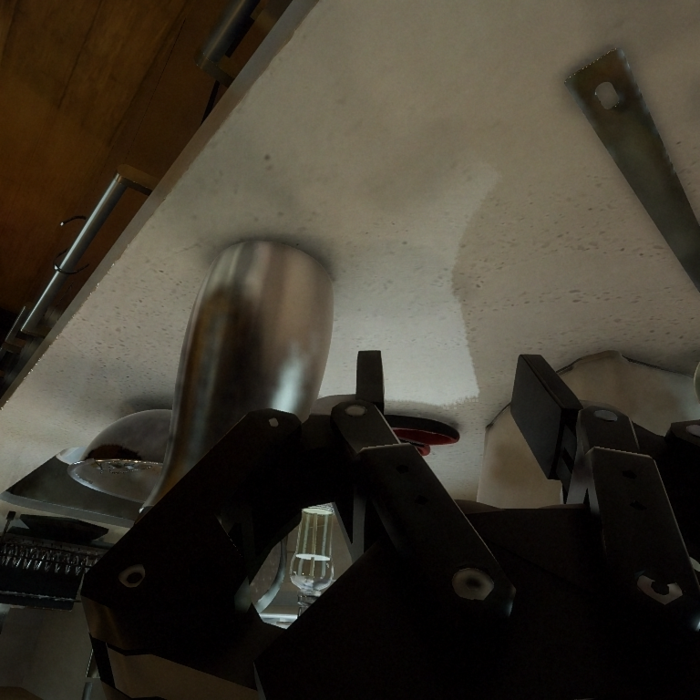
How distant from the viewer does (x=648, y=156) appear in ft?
0.79

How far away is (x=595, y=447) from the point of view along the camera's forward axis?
10.5 centimetres

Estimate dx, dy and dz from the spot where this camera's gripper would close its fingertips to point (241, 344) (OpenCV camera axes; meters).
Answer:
(-0.088, -0.012, 0.107)

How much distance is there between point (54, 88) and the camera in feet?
4.26

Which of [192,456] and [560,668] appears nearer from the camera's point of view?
[560,668]

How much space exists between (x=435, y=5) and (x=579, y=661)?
210 mm

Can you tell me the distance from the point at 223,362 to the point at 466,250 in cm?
15.3

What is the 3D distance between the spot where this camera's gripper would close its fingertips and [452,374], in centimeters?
28.4

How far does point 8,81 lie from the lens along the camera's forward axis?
129.0 centimetres

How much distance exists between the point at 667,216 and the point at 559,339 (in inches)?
5.19

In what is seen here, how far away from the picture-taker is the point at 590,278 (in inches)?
12.76

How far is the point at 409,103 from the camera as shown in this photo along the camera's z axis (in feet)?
0.76

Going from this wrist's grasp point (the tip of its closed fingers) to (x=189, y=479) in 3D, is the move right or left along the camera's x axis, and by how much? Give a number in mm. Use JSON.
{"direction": "left", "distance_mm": 62}

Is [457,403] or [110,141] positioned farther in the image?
[110,141]

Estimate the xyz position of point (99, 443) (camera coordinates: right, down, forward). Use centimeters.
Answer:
(-24.9, 9.3, 52.8)

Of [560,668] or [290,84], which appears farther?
[290,84]

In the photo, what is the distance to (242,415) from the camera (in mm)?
266

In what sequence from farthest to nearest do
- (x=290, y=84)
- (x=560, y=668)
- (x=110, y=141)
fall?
(x=110, y=141), (x=290, y=84), (x=560, y=668)

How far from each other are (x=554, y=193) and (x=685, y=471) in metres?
0.19

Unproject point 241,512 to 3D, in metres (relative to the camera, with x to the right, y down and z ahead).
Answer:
(-0.021, 0.031, 0.102)

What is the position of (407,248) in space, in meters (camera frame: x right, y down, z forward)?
(0.034, -0.060, 0.314)

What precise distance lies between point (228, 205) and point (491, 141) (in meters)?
0.14

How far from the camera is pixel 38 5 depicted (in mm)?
1122

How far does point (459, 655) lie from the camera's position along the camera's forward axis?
6.9cm

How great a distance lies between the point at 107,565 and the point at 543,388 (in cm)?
11.3

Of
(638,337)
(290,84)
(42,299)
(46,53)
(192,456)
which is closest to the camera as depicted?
(290,84)

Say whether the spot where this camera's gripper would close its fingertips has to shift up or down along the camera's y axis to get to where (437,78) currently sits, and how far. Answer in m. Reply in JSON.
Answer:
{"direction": "up", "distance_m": 0.122}
